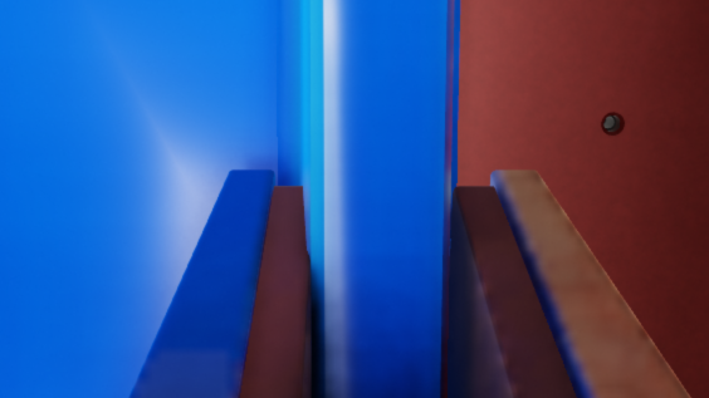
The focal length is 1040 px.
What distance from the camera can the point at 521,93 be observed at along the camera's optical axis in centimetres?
56.4

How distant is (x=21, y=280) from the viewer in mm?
87

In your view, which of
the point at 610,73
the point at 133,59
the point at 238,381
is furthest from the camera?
the point at 610,73

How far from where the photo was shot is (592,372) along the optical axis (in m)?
0.051

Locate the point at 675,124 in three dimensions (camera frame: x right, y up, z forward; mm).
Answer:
(174, 40, 568)

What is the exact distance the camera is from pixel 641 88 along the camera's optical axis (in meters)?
0.564

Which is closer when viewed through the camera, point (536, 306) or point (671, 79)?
point (536, 306)

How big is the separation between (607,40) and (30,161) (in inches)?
20.01

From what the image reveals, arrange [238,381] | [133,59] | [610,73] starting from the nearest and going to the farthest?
1. [238,381]
2. [133,59]
3. [610,73]

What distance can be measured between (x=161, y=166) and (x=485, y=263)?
32mm

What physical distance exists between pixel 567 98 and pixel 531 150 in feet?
0.111

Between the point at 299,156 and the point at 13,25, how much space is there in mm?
25

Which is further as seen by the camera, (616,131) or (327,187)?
(616,131)

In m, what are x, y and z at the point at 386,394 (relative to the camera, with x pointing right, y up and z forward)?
(0.002, -0.013, 0.067)

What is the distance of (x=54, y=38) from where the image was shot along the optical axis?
8.3cm

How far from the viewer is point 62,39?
0.083 metres

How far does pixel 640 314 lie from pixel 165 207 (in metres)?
0.533

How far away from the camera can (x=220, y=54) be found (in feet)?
0.275

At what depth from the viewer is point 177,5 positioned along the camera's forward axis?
0.083 metres

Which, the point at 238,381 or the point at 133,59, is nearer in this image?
the point at 238,381

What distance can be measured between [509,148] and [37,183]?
0.497 m

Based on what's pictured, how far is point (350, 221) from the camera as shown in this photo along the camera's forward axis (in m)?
0.065

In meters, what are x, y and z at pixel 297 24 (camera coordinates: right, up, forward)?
(-0.005, 0.014, 0.082)
